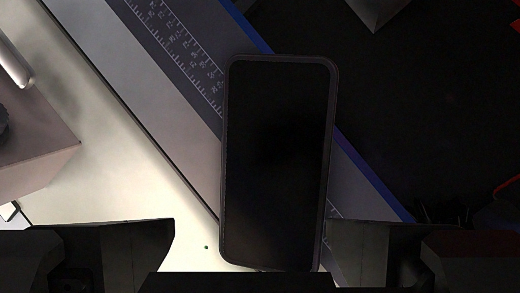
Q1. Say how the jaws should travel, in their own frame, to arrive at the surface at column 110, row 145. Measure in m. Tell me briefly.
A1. Approximately 0.124 meters left, 0.025 meters up and 0.112 meters forward.

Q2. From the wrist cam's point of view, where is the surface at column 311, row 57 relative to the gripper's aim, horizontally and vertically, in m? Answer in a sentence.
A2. Adjust 0.039 meters right and 0.094 meters up.

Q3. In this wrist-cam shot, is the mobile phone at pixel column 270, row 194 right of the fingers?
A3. yes

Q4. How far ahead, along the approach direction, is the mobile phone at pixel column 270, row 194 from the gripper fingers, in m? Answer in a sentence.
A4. I'd say 0.059 meters.

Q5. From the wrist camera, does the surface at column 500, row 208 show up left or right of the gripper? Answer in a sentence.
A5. Pretty sure it's right.

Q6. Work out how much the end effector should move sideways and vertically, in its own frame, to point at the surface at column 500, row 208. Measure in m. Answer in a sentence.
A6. The in-plane displacement from the gripper axis to the surface at column 500, row 208 amounts to 0.329 meters right and 0.086 meters down.

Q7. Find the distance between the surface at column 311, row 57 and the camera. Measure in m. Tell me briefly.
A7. About 0.221 meters from the camera.

